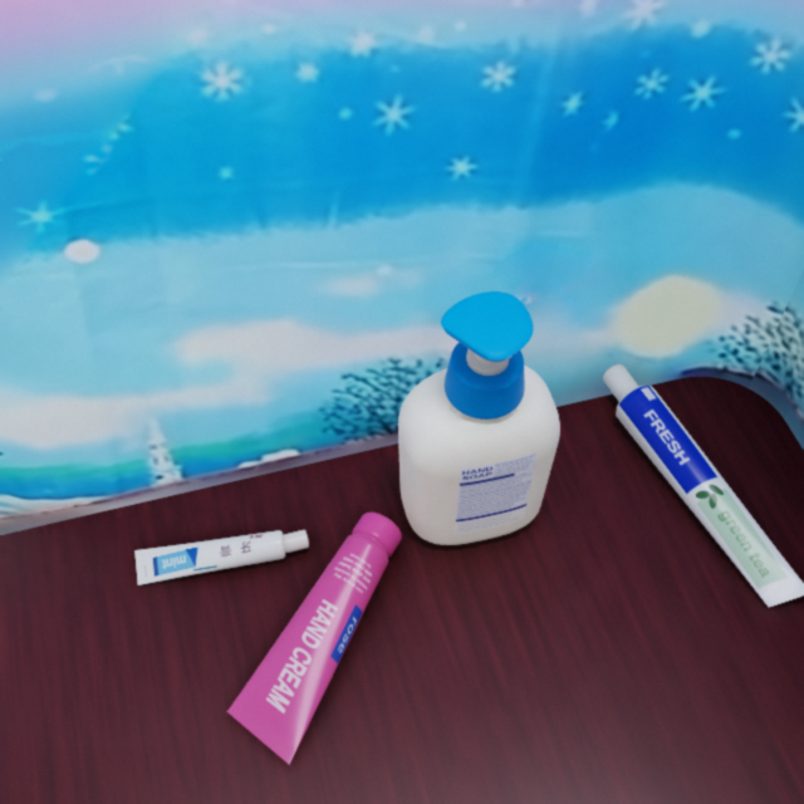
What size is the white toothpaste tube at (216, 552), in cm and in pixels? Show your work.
Physical span ≈ 9.2 cm
Opposite edges: (137, 567), (283, 541)
Span in pixels = √((283 − 137)² + (567 − 541)²) = 148 px
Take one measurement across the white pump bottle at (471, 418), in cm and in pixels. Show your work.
Physical span ≈ 9.1 cm
Opposite edges: (398, 418), (559, 418)
Span in pixels = 559 − 398 = 161 px
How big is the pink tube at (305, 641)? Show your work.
Physical span ≈ 13.0 cm
Opposite edges: (258, 738), (358, 534)
Span in pixels = √((358 − 258)² + (738 − 534)²) = 227 px
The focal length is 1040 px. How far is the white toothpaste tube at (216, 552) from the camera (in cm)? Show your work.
Distance = focal length × physical span / span in pixels = 1040 × 9.2 / 148 = 64.6 cm
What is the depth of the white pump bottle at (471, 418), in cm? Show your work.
Distance = focal length × physical span / span in pixels = 1040 × 9.1 / 161 = 58.8 cm
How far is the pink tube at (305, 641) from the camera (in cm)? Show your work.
Distance = focal length × physical span / span in pixels = 1040 × 13.0 / 227 = 59.6 cm
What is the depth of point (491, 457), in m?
0.577
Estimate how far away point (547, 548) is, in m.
0.660
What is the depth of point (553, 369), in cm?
71.7
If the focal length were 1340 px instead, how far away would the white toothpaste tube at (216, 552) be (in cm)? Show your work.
Distance = focal length × physical span / span in pixels = 1340 × 9.2 / 148 = 83.3 cm
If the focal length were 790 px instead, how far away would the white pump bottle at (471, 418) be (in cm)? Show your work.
Distance = focal length × physical span / span in pixels = 790 × 9.1 / 161 = 44.7 cm
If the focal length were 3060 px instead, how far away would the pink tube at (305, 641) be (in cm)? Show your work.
Distance = focal length × physical span / span in pixels = 3060 × 13.0 / 227 = 175.2 cm
